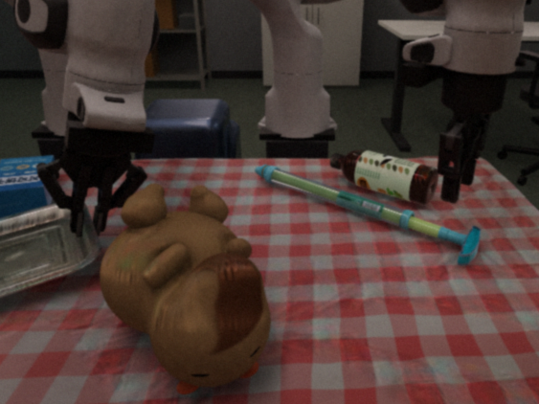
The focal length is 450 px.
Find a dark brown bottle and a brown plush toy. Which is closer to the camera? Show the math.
Dark brown bottle: at (414, 177), depth ~ 72.6 cm
Brown plush toy: at (190, 306), depth ~ 38.2 cm
Compare the depths: 38.2 < 72.6
Closer to the camera: brown plush toy
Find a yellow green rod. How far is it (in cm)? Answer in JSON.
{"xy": [288, 180], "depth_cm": 77.6}
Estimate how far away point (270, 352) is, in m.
0.466
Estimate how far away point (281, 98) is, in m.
0.997
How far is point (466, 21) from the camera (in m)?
0.498
